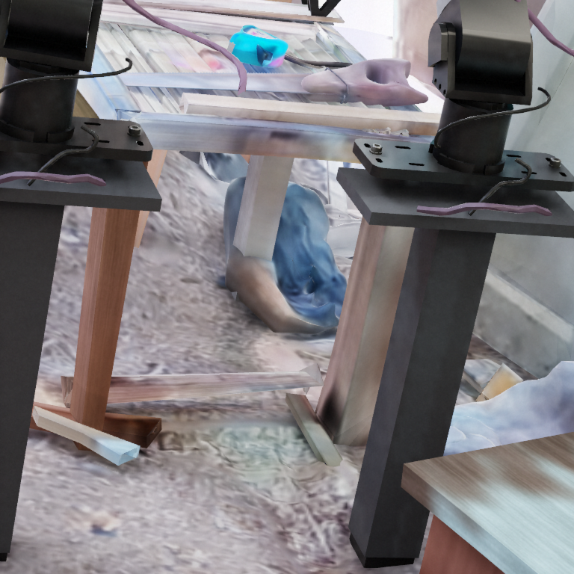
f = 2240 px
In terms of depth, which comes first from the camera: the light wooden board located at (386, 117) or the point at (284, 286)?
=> the light wooden board located at (386, 117)
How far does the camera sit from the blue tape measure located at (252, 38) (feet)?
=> 7.4 feet
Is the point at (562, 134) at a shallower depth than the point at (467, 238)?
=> no
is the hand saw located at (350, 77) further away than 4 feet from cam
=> yes
